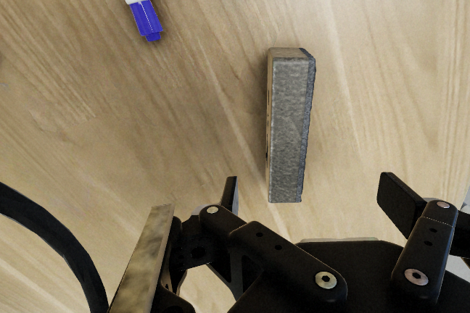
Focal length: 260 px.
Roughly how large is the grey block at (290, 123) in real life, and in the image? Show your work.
Physical span ~ 12.7 cm
Opposite edges: (289, 202), (292, 47)
Span in pixels = sqrt((292 - 289)**2 + (202 - 47)**2) = 155 px
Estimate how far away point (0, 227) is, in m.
0.298
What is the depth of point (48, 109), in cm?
23.2
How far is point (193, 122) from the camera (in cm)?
24.6
